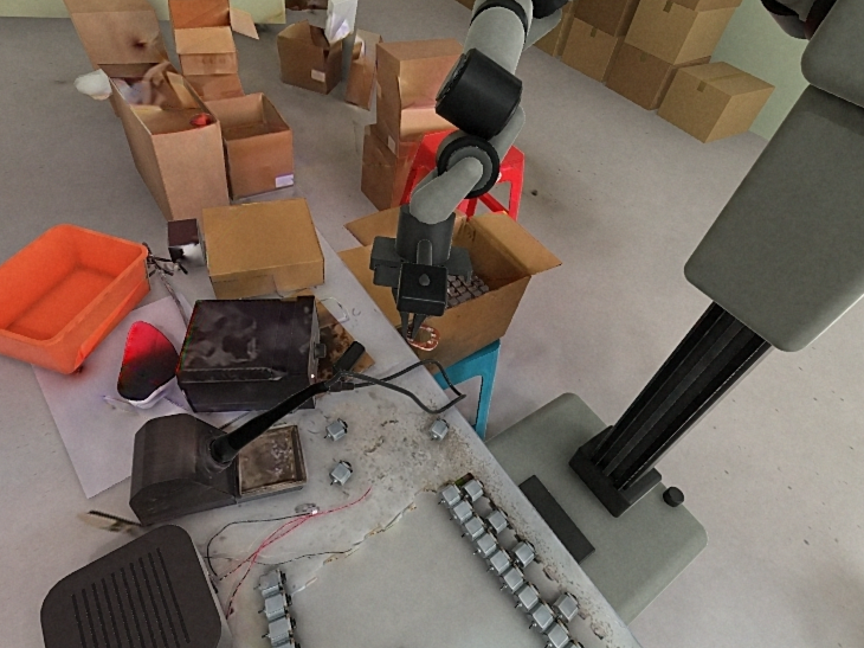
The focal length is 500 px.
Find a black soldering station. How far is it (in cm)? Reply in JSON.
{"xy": [283, 363], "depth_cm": 55.3}
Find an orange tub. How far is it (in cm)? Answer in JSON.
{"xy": [26, 308], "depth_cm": 66.1}
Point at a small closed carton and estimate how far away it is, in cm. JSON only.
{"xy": [266, 254], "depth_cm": 71.7}
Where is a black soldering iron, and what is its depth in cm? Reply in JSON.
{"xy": [239, 438], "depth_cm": 48.8}
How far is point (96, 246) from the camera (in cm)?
69.4
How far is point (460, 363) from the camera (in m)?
1.090
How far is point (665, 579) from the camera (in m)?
1.095
